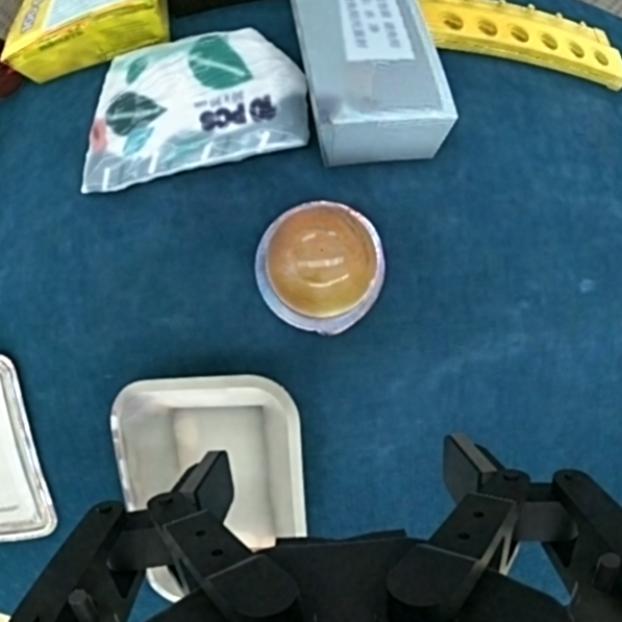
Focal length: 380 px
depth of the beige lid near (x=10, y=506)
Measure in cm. 25.1 centimetres
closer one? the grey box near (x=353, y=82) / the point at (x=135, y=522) The point at (x=135, y=522)
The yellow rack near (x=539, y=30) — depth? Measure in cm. 24.3 centimetres
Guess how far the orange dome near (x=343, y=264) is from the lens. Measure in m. 0.210 metres
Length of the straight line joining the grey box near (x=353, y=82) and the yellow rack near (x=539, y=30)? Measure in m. 0.217 metres
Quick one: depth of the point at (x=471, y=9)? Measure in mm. 244 millimetres
